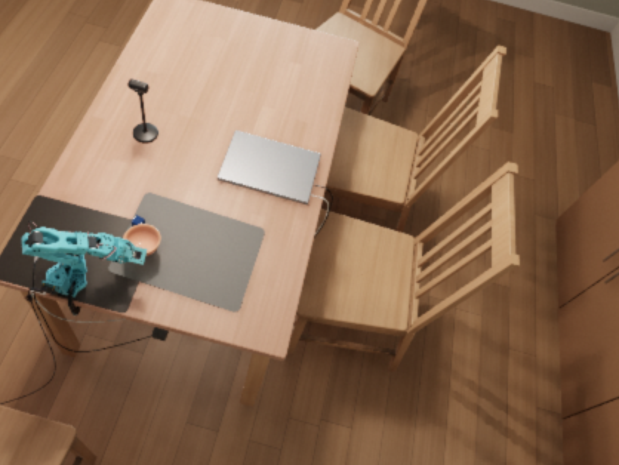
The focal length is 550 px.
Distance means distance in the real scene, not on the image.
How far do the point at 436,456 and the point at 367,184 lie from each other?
3.616 ft

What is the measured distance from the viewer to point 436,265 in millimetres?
1931

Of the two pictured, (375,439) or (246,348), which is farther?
(375,439)

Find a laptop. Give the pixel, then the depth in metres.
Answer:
[286,175], 1.812 metres

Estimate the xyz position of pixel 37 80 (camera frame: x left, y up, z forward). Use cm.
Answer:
(141.3, 78.9, 279.7)

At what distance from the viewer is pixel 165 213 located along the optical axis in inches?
65.99

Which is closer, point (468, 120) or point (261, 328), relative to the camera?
point (261, 328)

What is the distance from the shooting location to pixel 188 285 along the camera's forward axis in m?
1.575

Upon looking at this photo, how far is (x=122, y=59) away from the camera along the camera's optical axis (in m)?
1.968

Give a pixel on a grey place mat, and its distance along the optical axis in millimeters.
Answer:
[191,256], 1620 millimeters

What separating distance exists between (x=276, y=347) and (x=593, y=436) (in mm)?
1334

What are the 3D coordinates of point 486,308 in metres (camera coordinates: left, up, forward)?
(-0.806, -0.347, 2.573)

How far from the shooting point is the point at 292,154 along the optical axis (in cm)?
186.0

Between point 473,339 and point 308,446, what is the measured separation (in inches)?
34.38

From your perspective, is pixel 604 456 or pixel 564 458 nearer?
pixel 604 456

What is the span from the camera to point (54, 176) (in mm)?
1679

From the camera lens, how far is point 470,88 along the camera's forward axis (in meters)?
2.116

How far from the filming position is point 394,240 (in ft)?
7.047

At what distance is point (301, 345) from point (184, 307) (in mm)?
889
